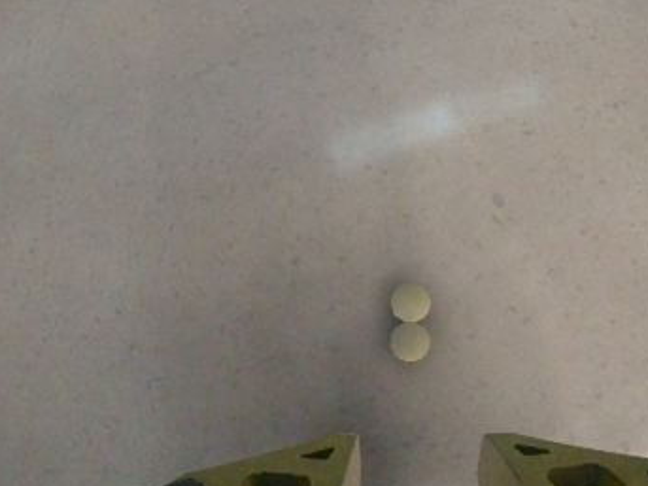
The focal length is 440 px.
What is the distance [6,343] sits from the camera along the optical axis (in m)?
0.14

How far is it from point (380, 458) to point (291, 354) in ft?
0.13

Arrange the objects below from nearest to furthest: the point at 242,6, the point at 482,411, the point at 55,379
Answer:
1. the point at 482,411
2. the point at 55,379
3. the point at 242,6

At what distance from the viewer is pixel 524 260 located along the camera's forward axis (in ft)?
0.40

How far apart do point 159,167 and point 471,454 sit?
136 millimetres

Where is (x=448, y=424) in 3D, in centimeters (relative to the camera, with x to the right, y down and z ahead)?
(3.4, 5.2, 11.4)

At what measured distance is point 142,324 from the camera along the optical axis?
13.5 cm

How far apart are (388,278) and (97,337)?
99mm

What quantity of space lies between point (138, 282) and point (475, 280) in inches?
4.18

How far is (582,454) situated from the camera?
2.32 inches

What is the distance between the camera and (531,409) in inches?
4.39

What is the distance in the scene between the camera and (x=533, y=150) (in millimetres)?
129

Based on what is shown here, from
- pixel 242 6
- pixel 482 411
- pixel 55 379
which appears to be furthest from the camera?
pixel 242 6

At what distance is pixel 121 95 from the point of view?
0.16 metres

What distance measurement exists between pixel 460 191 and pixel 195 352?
9.5 centimetres

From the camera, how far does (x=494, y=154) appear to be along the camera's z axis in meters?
0.13

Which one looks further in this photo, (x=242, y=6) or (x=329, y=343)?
(x=242, y=6)

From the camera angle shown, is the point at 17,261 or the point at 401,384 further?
the point at 17,261

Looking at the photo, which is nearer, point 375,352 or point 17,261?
point 375,352

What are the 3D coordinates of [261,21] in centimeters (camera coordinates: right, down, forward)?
(-2.6, -8.5, 15.6)

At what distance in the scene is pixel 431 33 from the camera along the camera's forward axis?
0.14 m

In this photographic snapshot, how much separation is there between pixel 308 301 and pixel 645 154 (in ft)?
0.41

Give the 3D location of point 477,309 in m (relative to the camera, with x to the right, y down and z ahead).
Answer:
(0.044, 0.019, 0.121)
